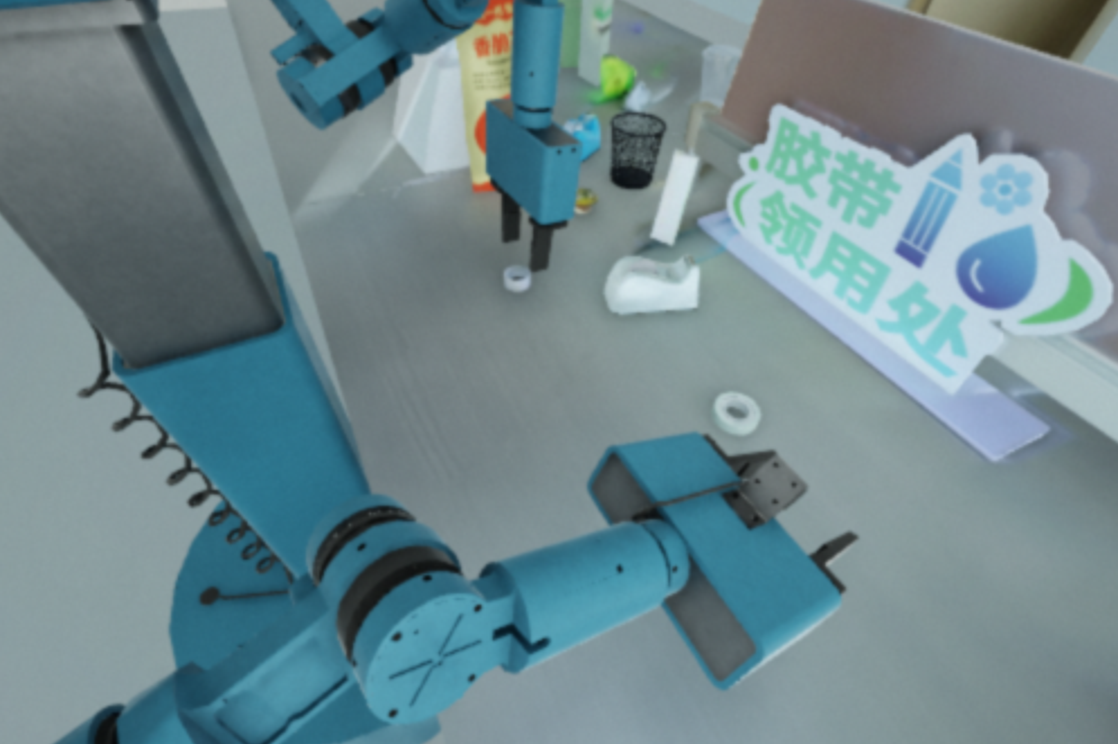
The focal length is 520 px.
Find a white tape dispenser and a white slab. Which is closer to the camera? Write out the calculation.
White tape dispenser: pixel (619, 291), depth ≈ 64.7 cm
White slab: pixel (666, 232), depth ≈ 76.9 cm
Depths: 64.7 < 76.9
Answer: white tape dispenser
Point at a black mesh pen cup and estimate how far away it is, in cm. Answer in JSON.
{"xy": [644, 180], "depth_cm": 91.4}
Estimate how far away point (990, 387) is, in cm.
60.3
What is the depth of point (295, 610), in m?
0.23
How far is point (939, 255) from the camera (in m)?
0.54
